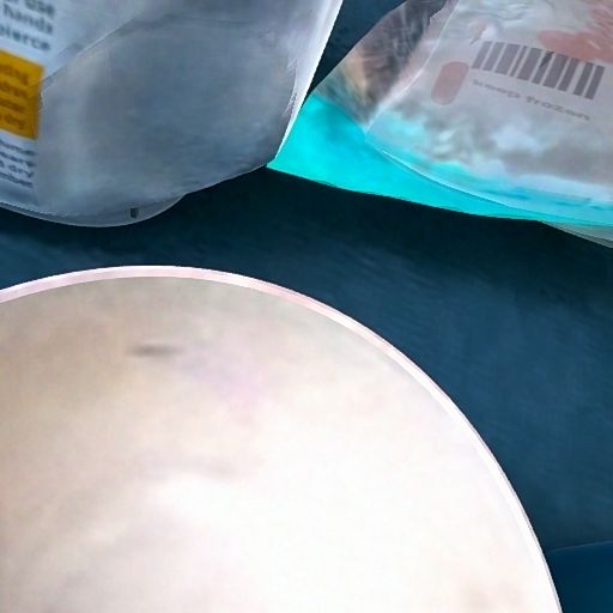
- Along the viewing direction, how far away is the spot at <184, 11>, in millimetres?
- 85 millimeters
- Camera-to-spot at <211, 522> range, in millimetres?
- 119 millimeters
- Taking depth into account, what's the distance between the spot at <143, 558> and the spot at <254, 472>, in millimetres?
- 29 millimeters
